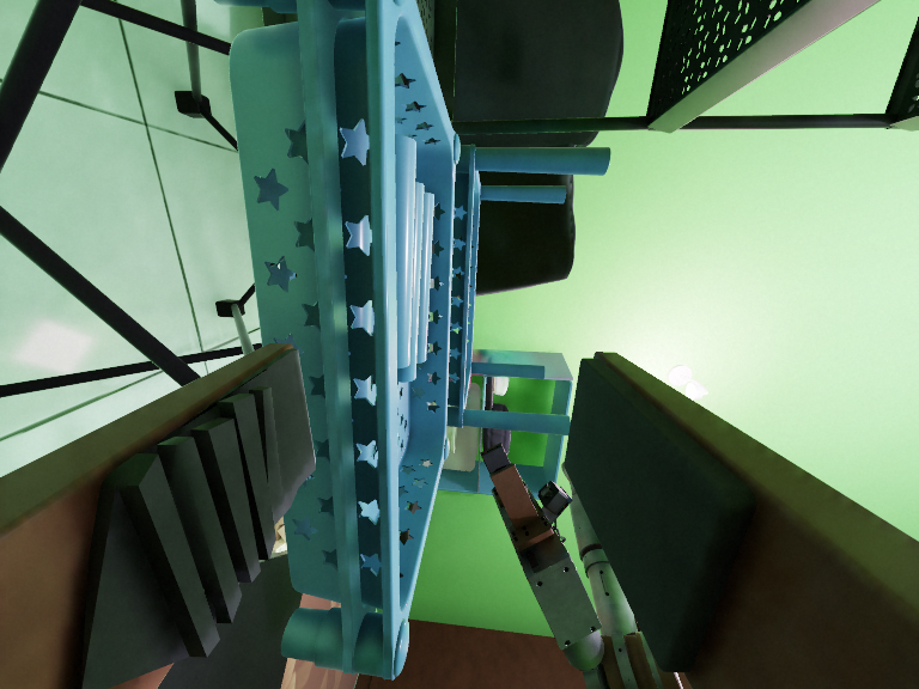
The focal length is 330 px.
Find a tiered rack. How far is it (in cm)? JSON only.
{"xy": [784, 36], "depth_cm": 20.3}
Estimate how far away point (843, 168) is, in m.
1.087
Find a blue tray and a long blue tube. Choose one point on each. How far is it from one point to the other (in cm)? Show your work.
Blue tray: pixel (282, 73), depth ≈ 10.0 cm
Long blue tube: pixel (560, 195), depth ≈ 43.4 cm
Difference in the image plane ≈ 22.1 cm
Depth difference = 43.4 - 10.0 = 33.4 cm
Distance = sqrt(difference in the image plane^2 + depth difference^2) = sqrt(22.1^2 + 33.4^2) = 40.0 cm
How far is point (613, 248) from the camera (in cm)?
123.4
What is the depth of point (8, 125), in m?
0.208
